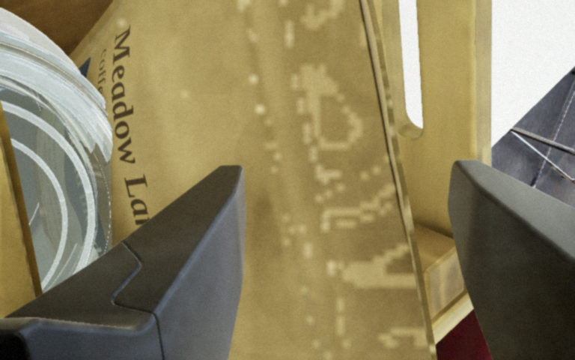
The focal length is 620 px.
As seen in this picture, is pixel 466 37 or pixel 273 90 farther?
pixel 466 37

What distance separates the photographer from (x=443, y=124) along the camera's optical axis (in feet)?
0.685

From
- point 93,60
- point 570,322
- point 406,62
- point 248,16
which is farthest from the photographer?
point 406,62

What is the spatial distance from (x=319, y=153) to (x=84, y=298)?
5.9 centimetres

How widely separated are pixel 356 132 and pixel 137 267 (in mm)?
48

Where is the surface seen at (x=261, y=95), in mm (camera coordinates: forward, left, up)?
(124, 5, 17)

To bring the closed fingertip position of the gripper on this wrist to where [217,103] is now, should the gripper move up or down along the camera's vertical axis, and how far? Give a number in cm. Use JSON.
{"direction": "up", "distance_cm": 1.8}

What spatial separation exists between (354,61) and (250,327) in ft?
0.230

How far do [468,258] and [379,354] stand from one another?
2.5cm

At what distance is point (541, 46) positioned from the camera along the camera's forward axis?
49.0 cm

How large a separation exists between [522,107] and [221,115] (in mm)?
416

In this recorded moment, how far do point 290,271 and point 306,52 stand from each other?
0.045 m

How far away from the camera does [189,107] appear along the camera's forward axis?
0.142 meters

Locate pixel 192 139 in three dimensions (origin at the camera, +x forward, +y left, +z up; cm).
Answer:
(14.3, 2.2, 0.9)

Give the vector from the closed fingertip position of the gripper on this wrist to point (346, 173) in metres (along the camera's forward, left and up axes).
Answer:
(-0.004, 0.000, 0.003)

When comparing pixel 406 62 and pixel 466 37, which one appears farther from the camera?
pixel 406 62

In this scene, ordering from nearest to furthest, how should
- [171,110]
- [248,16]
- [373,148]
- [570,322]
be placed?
[570,322] → [373,148] → [248,16] → [171,110]

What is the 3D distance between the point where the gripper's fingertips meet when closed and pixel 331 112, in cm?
1.5

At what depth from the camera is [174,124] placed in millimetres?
147

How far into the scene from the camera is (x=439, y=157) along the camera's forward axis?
0.217 m

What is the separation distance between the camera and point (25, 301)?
0.091 m

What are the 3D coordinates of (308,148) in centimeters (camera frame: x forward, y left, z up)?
(11.7, -0.4, 0.6)

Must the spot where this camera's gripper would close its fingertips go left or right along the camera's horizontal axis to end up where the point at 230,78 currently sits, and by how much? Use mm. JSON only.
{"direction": "left", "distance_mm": 23}

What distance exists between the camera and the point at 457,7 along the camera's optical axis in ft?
0.608

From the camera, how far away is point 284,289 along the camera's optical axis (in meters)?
0.131

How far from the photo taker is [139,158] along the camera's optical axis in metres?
0.160

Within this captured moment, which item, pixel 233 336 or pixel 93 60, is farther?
pixel 93 60
